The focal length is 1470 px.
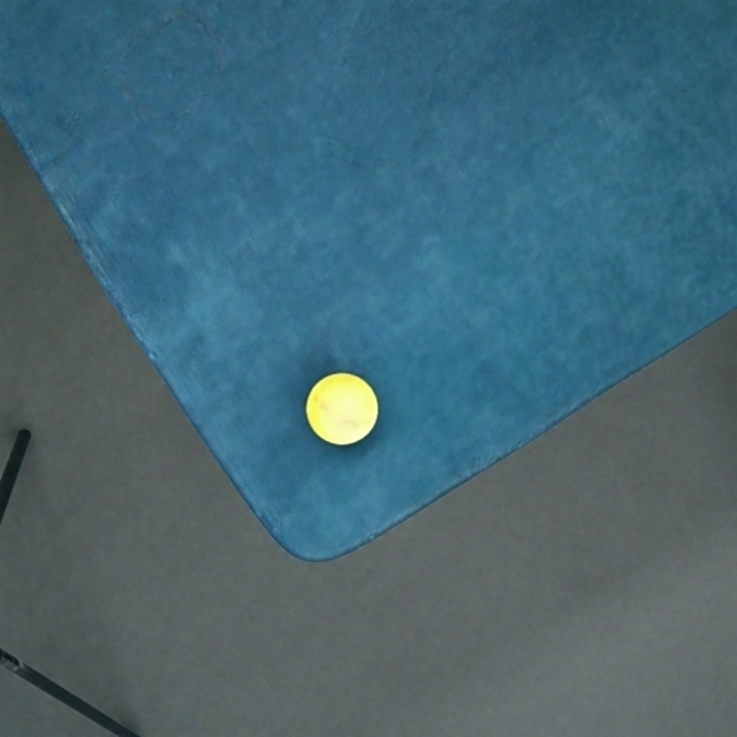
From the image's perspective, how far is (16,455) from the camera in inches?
77.27

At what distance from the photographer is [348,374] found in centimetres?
130.2

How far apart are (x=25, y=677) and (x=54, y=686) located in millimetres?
68

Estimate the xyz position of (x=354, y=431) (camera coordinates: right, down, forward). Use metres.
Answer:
(-0.013, 0.055, 1.285)

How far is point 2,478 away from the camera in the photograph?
1905 mm

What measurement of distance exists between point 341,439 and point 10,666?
0.631 metres

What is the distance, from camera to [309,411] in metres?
1.295

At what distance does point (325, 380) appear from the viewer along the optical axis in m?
1.296

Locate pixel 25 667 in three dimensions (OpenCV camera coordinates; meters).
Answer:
(-0.403, 0.351, 1.729)

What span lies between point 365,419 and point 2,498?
0.744 meters

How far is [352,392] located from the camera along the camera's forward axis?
1.282 meters

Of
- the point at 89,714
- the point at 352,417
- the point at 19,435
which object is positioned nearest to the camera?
the point at 352,417

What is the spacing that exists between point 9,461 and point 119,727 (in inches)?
15.19

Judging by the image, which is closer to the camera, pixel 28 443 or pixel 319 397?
pixel 319 397

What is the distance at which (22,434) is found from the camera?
2017 millimetres

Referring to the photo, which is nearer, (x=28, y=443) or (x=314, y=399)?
(x=314, y=399)

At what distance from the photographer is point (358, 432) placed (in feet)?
4.228
